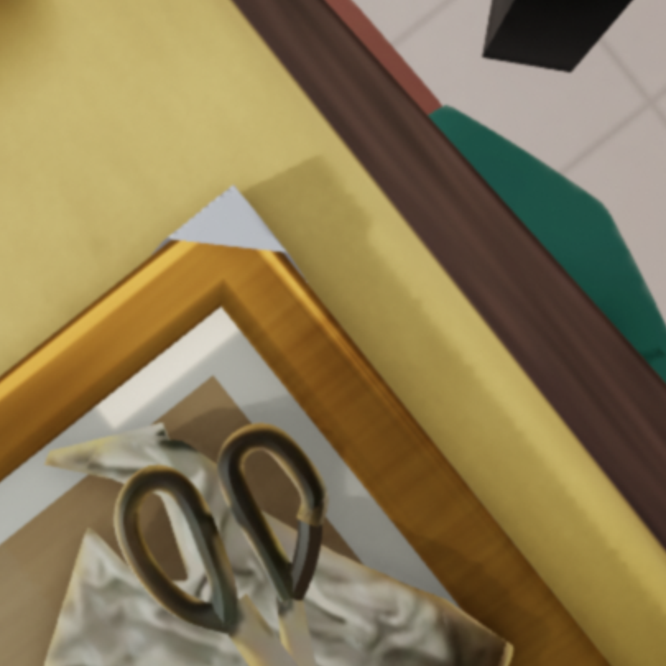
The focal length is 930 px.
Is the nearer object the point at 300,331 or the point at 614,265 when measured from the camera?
the point at 300,331

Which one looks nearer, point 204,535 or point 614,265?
point 204,535

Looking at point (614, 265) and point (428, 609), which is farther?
point (614, 265)

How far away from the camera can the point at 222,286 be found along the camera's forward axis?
0.362 metres

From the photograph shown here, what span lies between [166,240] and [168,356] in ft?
0.146

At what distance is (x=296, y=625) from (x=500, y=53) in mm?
1051

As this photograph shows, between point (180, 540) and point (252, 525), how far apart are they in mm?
34

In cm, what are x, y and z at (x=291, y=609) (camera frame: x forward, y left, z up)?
(32.9, 1.5, -10.0)

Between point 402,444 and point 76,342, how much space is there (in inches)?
5.15

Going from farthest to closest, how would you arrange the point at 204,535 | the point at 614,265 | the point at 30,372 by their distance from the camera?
the point at 614,265 > the point at 30,372 > the point at 204,535

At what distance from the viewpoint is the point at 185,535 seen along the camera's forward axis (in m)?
0.342

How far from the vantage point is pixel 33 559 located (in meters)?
0.354

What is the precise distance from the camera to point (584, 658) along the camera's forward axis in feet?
1.161

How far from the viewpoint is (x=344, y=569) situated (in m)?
0.342

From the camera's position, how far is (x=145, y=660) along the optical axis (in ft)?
1.104

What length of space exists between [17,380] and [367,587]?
15.4cm

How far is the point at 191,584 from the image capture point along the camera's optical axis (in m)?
0.338

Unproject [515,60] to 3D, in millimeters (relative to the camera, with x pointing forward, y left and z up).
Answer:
(1259, -235, 351)

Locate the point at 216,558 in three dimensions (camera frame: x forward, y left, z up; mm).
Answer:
(326, 42, -80)

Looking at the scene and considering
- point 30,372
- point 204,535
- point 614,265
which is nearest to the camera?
point 204,535

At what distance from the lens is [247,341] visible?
36.5 cm

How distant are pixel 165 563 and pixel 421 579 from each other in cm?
10.1

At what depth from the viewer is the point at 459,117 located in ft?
3.938
